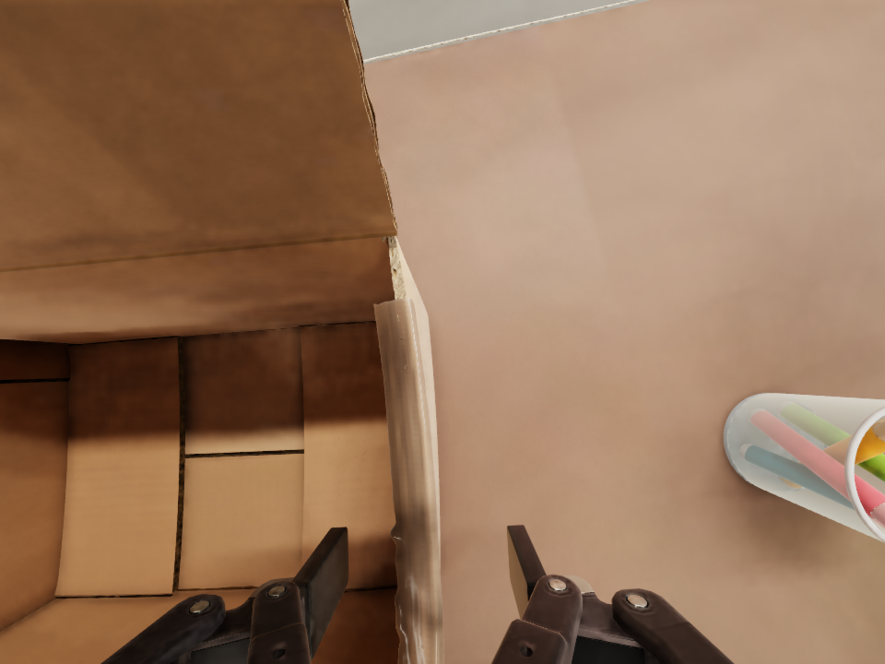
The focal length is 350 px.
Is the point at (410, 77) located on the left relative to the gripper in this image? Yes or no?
yes

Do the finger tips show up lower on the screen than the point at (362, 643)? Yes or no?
no

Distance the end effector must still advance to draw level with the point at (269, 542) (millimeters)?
~156 millimeters

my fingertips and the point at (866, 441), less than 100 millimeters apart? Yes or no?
no

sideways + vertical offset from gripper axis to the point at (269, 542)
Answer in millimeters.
150 millimeters to the left, 81 millimeters down

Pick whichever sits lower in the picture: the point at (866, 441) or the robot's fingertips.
the robot's fingertips

